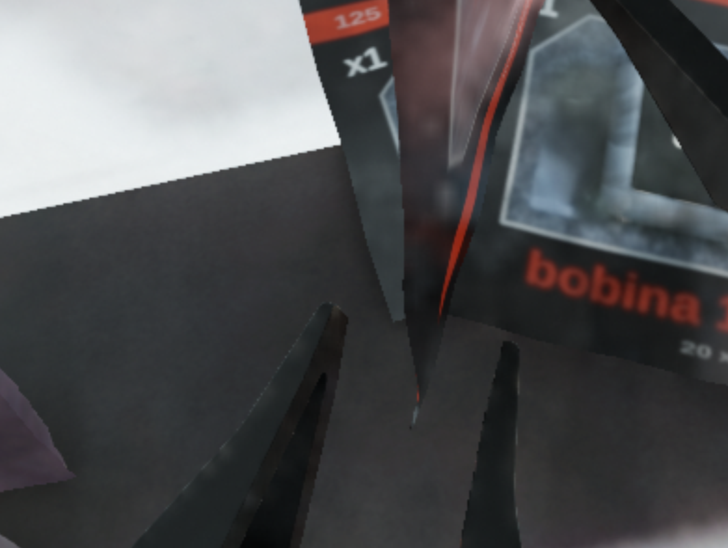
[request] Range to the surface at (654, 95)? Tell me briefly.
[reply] 150 mm.
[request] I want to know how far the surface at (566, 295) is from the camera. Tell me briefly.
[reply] Roughly 294 mm from the viewpoint.
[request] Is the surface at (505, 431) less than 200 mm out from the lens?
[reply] yes
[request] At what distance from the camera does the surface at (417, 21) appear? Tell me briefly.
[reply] It's about 95 mm away.
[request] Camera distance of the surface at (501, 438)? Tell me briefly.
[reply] 141 mm, roughly.
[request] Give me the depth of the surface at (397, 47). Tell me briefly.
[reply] Maybe 88 mm.
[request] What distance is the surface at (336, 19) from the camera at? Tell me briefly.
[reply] About 420 mm.
